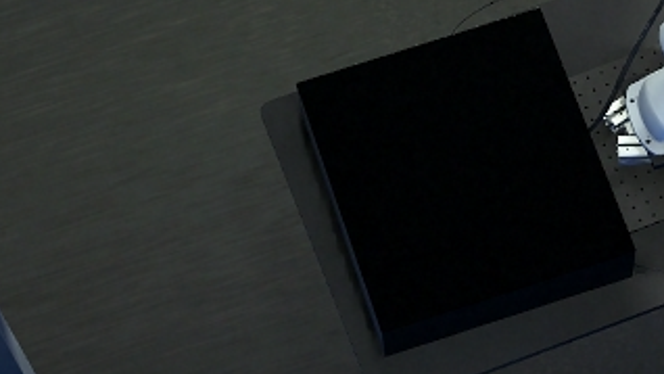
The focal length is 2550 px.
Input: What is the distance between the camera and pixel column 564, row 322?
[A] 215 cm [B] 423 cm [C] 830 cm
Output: [B] 423 cm
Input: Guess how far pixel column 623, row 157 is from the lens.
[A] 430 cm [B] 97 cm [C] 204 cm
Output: [A] 430 cm
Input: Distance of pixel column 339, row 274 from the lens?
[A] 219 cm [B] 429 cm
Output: [B] 429 cm
